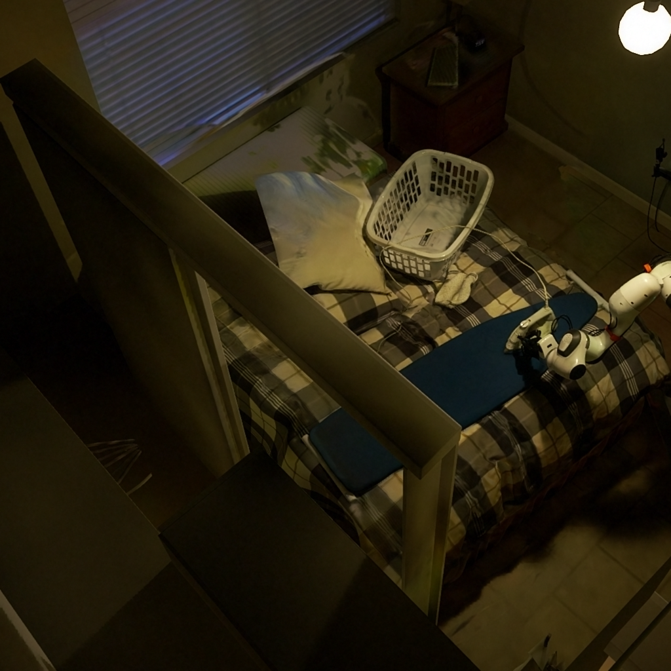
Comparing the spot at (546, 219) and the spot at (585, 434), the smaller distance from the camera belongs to the spot at (585, 434).
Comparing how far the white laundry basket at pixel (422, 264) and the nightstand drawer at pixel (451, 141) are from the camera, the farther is the nightstand drawer.
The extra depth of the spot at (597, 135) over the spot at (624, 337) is 1.21 metres.
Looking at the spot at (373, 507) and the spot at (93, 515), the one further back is the spot at (373, 507).
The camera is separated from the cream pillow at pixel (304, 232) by 3.66 metres.
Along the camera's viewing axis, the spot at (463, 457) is 3.37 metres out.
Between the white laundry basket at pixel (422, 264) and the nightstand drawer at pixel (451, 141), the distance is 1.47 metres.
